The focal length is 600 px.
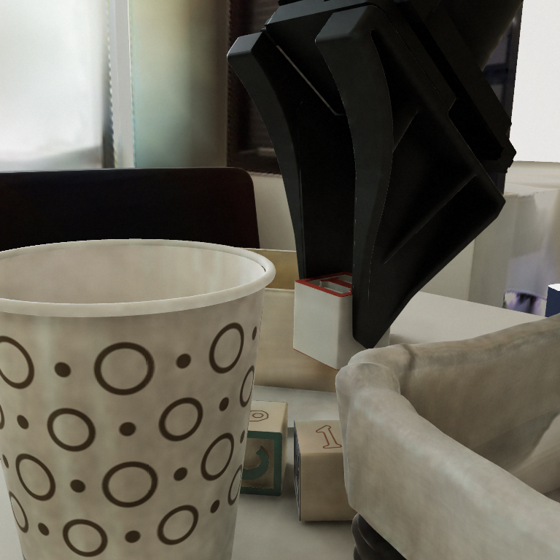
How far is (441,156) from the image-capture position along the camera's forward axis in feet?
0.75

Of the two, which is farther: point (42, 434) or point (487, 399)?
point (487, 399)

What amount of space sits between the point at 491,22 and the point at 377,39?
0.225 ft

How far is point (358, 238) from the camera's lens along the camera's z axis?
8.81 inches

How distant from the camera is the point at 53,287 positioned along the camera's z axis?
0.658 ft

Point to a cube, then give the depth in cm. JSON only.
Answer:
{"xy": [333, 332], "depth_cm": 23.6}

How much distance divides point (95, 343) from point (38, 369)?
16 millimetres

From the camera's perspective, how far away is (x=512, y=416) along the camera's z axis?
0.22m

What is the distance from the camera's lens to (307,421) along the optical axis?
261mm

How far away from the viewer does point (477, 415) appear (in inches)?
8.06

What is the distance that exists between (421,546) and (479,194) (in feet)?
0.47

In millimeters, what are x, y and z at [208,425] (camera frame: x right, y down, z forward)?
(-19, 38, 155)

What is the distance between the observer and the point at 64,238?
1.00 metres

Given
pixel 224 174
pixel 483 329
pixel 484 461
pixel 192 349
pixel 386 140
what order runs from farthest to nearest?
1. pixel 224 174
2. pixel 483 329
3. pixel 386 140
4. pixel 192 349
5. pixel 484 461

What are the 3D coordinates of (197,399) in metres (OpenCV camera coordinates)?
(-0.021, 0.030, 0.150)

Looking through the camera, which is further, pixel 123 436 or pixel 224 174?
pixel 224 174

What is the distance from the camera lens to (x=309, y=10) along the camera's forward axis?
20.4 cm

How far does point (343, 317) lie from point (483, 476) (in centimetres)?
11.8
